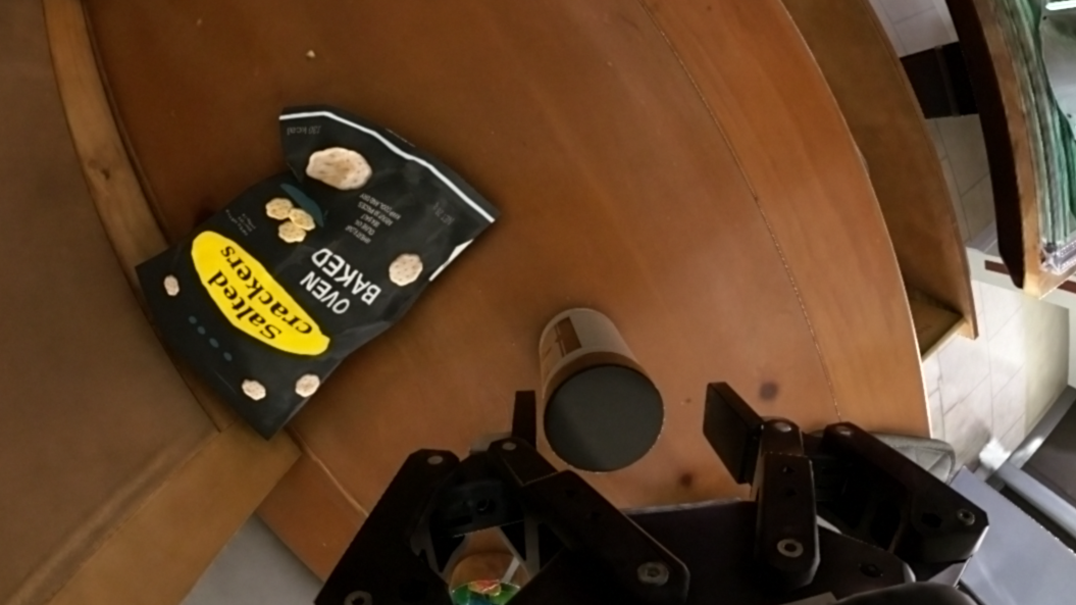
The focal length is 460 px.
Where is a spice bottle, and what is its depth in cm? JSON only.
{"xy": [557, 348], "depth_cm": 19.5}
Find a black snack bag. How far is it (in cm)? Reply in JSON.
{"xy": [358, 270], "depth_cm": 19.7}
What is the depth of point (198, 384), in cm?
20.2
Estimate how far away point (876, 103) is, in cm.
38.2
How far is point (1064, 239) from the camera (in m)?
0.33
